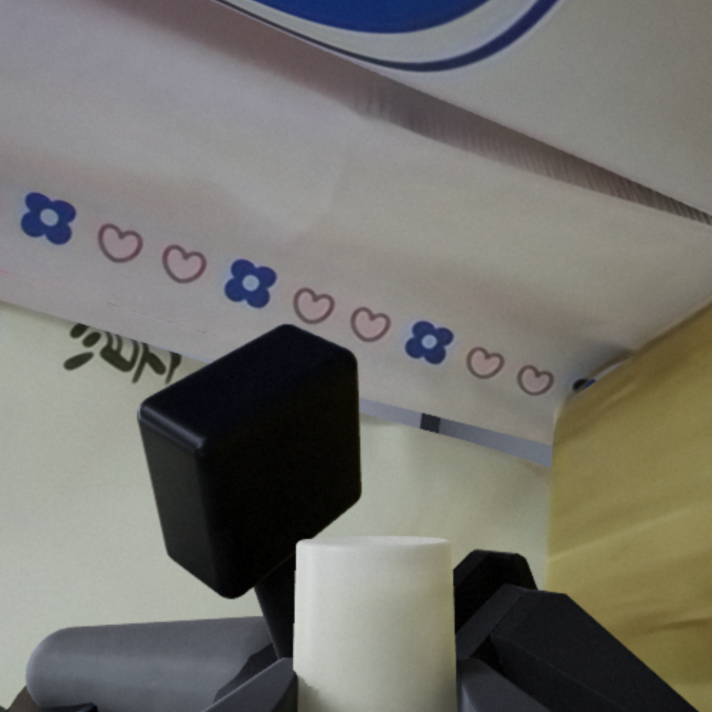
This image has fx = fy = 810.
Query: The white cap at <388, 589> is how far from the camera, in millimeters?
Result: about 73 mm
Query: Can you tell how far point <708, 323> is from the camera, in millimeters?
Result: about 461 mm
Query: From the camera, how far is point <346, 372>, in millimeters?
Result: about 163 mm
